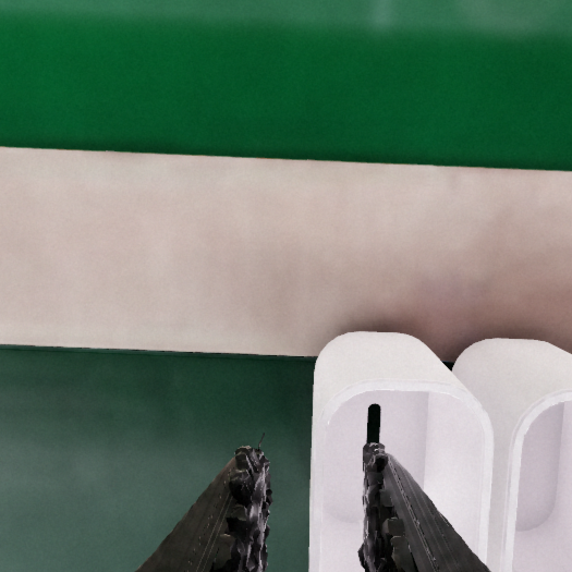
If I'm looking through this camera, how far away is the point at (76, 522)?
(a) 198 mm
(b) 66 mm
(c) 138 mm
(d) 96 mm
c
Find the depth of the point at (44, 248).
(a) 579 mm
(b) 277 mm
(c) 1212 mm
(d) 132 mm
d
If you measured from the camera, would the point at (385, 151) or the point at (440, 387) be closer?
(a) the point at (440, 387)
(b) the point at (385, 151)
a
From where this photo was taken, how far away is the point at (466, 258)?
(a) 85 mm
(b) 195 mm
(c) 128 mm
c
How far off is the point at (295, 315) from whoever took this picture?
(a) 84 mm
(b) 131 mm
b
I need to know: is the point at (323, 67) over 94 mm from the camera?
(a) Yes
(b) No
a
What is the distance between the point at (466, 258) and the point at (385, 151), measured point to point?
29 mm.
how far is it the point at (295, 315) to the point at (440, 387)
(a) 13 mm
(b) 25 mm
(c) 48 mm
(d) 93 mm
c
